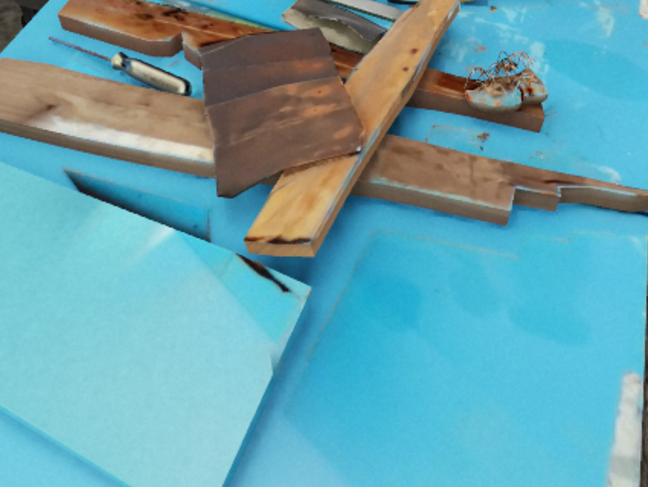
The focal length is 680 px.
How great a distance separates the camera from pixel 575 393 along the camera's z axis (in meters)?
0.53

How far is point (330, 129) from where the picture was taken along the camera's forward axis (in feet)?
2.02

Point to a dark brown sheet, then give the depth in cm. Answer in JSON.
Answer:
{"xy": [278, 103], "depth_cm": 65.2}

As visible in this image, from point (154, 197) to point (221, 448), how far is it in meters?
0.26

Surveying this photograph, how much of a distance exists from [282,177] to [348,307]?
12.8cm

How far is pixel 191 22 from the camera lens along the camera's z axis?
74.9 centimetres

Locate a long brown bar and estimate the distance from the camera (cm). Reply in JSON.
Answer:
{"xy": [389, 78], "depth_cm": 66.6}

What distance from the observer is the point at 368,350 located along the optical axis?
0.56 meters

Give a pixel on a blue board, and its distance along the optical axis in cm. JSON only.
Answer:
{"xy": [48, 270], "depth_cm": 56.4}

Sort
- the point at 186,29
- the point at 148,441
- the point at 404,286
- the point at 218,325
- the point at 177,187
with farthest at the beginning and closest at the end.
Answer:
the point at 186,29 → the point at 177,187 → the point at 404,286 → the point at 218,325 → the point at 148,441

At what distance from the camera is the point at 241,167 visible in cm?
61.3

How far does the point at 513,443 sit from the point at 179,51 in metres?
0.53

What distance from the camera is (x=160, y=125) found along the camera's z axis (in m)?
0.67

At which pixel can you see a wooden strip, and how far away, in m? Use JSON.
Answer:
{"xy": [136, 118], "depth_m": 0.672}

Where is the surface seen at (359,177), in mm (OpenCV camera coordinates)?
(33, -61, 626)

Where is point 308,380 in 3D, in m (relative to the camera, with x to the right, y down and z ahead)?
(-0.011, 0.107, 0.543)

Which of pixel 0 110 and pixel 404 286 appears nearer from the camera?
pixel 404 286

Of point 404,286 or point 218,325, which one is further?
point 404,286

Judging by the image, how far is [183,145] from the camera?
65.2 cm

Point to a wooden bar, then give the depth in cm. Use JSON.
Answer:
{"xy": [153, 35], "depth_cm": 73.7}

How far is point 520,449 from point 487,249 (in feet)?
0.60

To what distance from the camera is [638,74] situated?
756 millimetres
